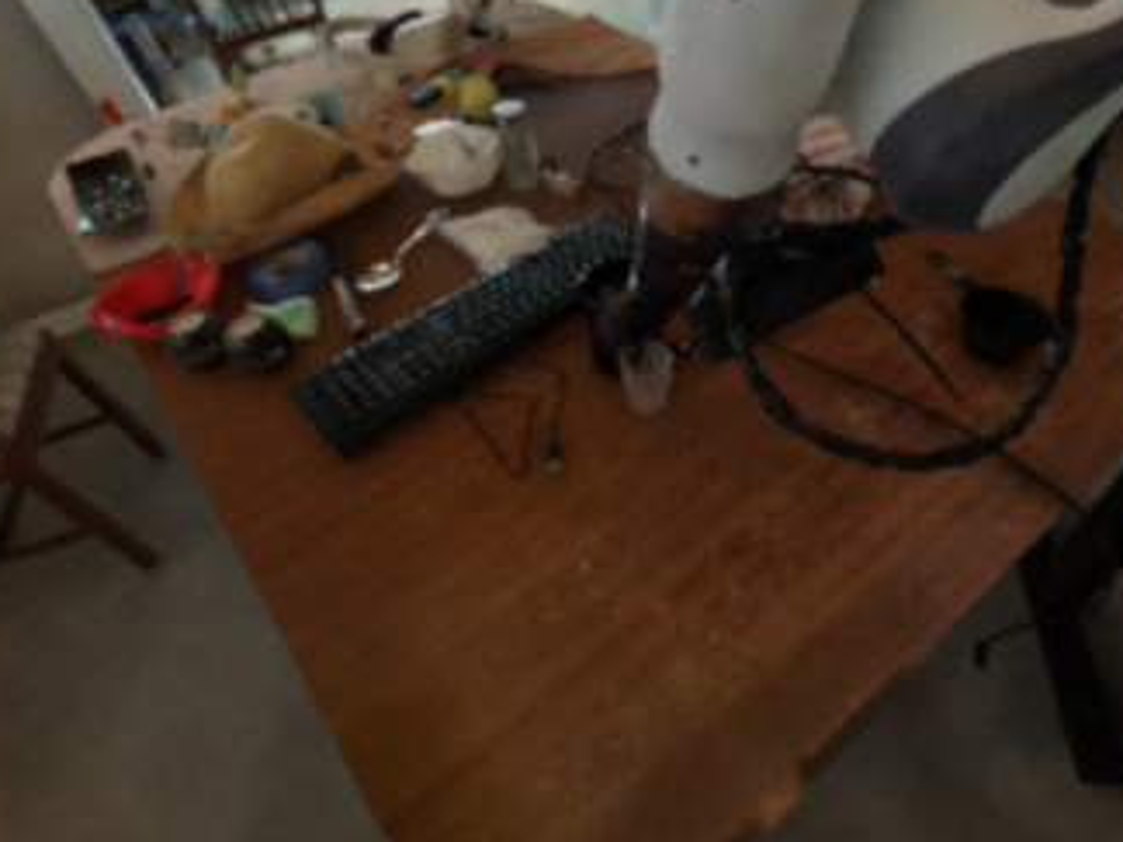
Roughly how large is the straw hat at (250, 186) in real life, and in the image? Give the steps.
Real size ≈ 31.5 cm
Edge pixels: (163, 231), (361, 131)
Size in pixels = sqrt((361 - 163)^2 + (231 - 131)^2) = 222 px
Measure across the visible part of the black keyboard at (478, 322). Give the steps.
Real size ≈ 44.0 cm
Edge pixels: (314, 425), (630, 228)
Size in pixels = sqrt((630 - 314)^2 + (425 - 228)^2) = 372 px
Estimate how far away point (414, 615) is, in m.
0.542
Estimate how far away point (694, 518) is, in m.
0.578
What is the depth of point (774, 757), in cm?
45.3
